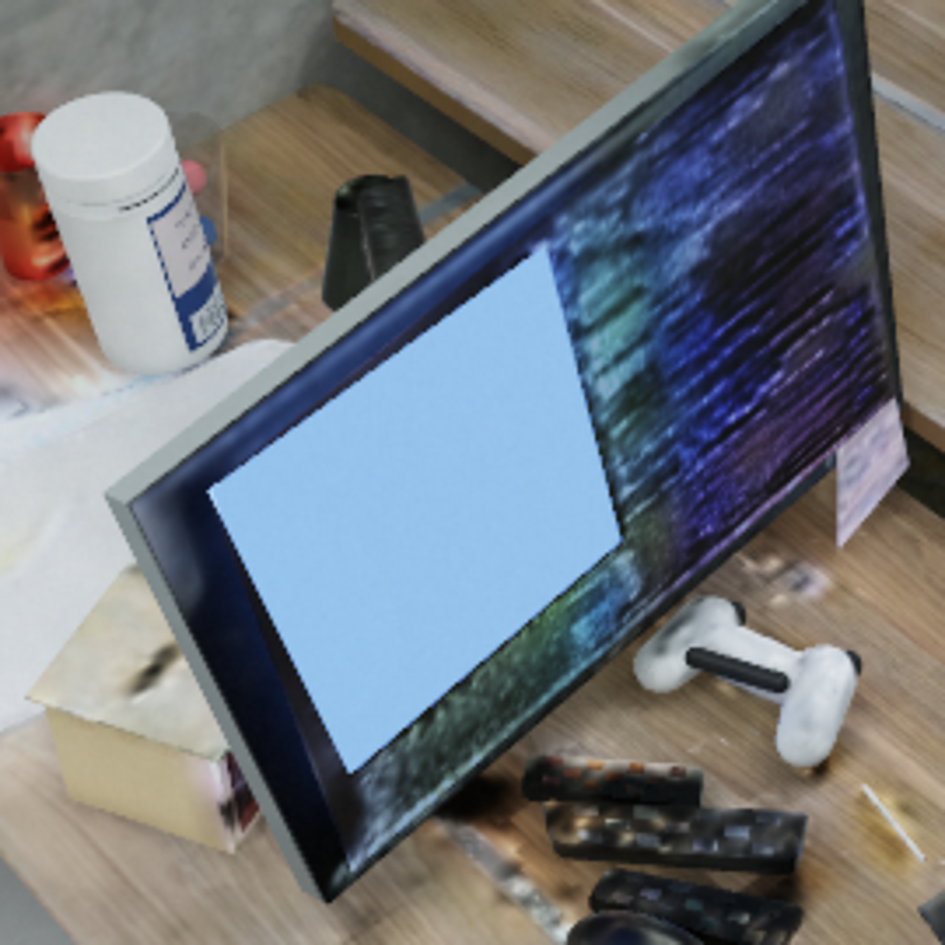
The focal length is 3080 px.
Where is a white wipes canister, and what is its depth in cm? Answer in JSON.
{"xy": [110, 187], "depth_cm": 231.1}
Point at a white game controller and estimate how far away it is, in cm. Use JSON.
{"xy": [764, 673], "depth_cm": 212.7}
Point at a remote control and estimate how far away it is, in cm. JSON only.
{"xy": [582, 782], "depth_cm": 211.1}
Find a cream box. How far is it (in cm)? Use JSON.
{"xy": [197, 803], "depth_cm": 208.9}
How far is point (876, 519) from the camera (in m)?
2.286
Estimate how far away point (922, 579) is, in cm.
224.1
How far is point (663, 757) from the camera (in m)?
2.143
